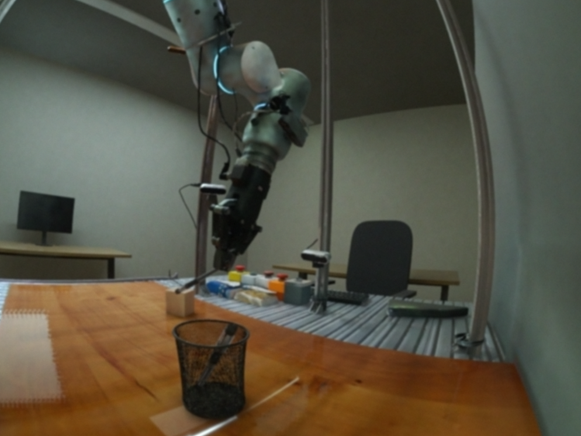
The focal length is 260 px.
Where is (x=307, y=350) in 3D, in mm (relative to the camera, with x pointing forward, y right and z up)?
(467, 32, -256)

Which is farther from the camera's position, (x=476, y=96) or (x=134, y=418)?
(x=476, y=96)

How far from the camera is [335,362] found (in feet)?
1.353

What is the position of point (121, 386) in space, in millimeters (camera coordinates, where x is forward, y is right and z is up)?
(254, -229, -227)

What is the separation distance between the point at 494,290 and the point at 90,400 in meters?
0.940

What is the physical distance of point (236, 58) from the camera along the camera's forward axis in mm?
409

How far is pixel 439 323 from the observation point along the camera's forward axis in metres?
0.631

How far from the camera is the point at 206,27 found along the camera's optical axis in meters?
0.375

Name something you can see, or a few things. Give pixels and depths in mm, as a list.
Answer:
- black pen holder (218, 412): 246 mm
- black keyboard (360, 300): 835 mm
- tissue pack (263, 298): 810 mm

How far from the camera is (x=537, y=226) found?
29.0 cm

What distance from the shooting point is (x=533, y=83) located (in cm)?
23.1

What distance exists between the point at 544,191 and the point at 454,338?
1.048 feet

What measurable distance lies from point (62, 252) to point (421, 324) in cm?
231.5

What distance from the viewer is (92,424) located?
162 millimetres

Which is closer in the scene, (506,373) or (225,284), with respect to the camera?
(506,373)

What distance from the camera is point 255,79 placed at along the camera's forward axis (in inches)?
17.01

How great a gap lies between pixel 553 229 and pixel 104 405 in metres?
0.608

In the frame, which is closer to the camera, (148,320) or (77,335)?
(77,335)
